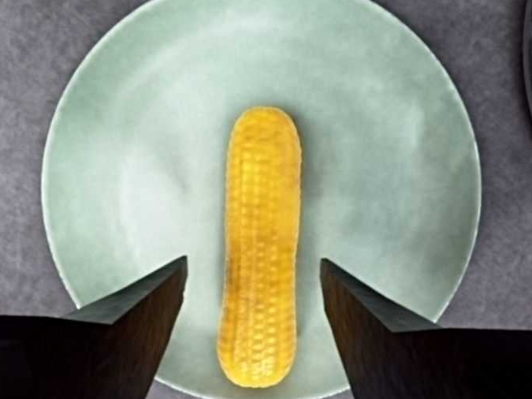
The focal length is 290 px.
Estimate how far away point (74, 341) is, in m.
0.07
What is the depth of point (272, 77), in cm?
14.6
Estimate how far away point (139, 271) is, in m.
0.16
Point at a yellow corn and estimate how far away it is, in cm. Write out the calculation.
Position in the image: (264, 177)
Edge pixels: (254, 387), (269, 107)
Size in the image = sqrt((269 - 254)^2 + (387 - 107)^2) = 280 px
Actual size ≈ 12.4 cm
Distance from the camera = focal length * actual size / size in the image = 290 * 12.4 / 280 = 12.8 cm
